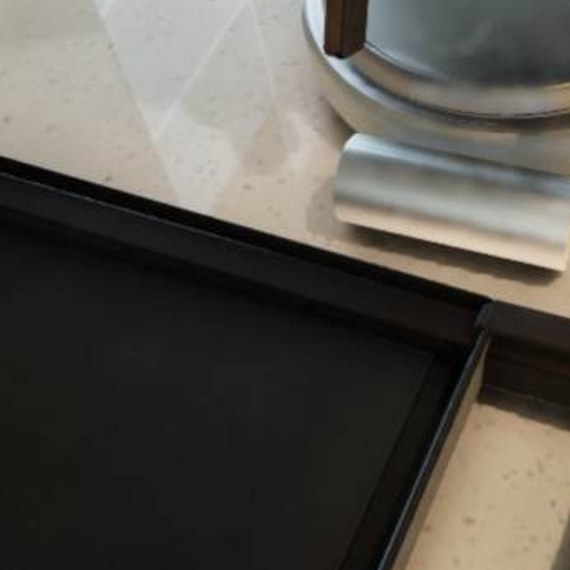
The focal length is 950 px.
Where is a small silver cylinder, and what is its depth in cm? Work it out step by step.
Pixel: (425, 182)
Edges: (446, 245), (466, 155)
Size in pixels = √((466 - 446)² + (245 - 155)²) = 92 px
Physical size ≈ 3.0 cm
Depth = focal length · physical size / size in pixels = 950 · 3.0 / 92 = 31.0 cm
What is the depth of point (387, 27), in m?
0.336
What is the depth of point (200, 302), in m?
0.312
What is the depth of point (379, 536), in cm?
26.4
